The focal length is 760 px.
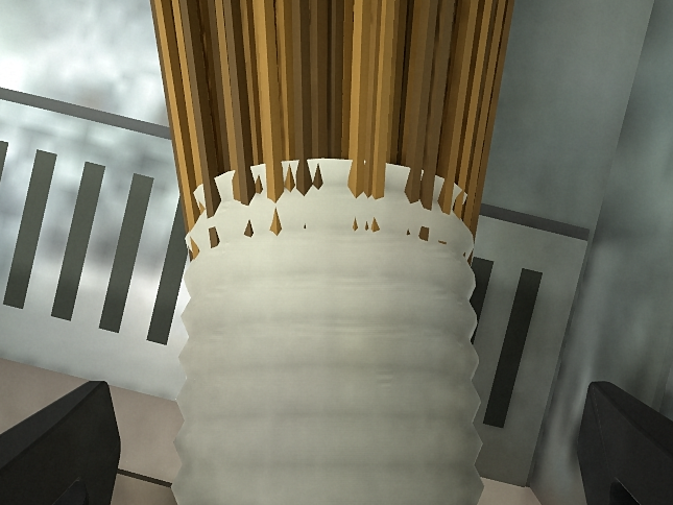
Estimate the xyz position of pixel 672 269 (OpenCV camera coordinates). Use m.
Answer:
(0.060, 0.003, 0.134)

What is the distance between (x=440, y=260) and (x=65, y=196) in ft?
0.39

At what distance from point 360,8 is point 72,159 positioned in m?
0.11

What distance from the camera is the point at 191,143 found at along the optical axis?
0.372ft

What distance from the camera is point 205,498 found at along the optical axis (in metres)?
0.10

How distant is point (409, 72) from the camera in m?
0.11

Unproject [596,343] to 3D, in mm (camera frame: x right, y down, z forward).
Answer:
(57, 20, 164)

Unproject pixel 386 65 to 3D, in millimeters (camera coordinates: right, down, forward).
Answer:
(7, -25, 102)

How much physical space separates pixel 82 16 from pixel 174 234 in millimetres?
58

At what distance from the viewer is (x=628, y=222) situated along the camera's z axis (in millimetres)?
163

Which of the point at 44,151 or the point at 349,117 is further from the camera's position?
the point at 44,151

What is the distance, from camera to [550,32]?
0.18 meters

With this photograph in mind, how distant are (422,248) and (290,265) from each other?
1.8cm

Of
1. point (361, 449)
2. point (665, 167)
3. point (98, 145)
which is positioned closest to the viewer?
point (361, 449)

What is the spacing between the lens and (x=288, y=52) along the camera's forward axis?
0.10m

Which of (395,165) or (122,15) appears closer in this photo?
(395,165)

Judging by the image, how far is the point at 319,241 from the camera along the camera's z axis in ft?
0.32

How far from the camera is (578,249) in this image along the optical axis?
0.18m

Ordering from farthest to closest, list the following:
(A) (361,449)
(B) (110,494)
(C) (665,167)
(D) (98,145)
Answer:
(D) (98,145) → (C) (665,167) → (B) (110,494) → (A) (361,449)

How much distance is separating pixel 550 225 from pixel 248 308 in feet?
0.36

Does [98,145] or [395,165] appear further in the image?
[98,145]

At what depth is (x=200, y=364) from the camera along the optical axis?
10.2 cm
